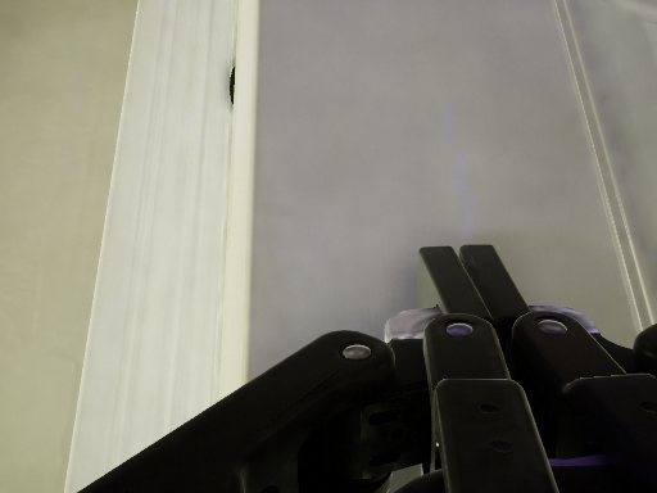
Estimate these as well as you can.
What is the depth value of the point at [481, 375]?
11.0 cm
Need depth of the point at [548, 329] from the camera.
12.3 cm
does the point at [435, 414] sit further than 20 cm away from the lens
No
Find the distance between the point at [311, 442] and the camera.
12.5 cm
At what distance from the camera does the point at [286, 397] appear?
10.6 cm
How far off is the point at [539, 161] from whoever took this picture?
21.1 cm
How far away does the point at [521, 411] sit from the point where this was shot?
9.5 cm
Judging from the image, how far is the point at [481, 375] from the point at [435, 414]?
1.2 cm
